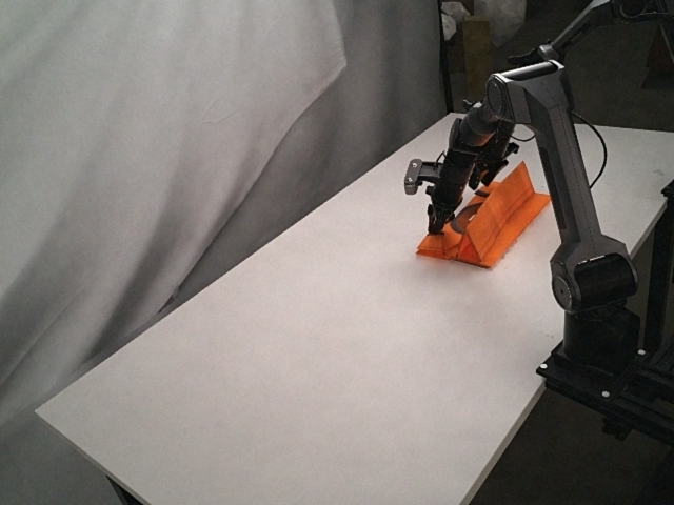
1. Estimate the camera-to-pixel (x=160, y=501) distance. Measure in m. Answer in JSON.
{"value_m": 0.86}
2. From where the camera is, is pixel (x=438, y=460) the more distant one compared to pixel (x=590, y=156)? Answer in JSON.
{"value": false}
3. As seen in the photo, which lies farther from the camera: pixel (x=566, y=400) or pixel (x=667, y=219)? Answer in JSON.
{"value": "pixel (x=566, y=400)"}
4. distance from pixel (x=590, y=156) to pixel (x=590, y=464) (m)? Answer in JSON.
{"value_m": 0.80}
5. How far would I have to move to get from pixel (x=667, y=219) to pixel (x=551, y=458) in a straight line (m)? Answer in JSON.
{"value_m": 0.69}
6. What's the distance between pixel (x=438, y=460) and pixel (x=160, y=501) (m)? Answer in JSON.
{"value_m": 0.39}
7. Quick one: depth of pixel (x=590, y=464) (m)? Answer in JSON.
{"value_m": 1.64}
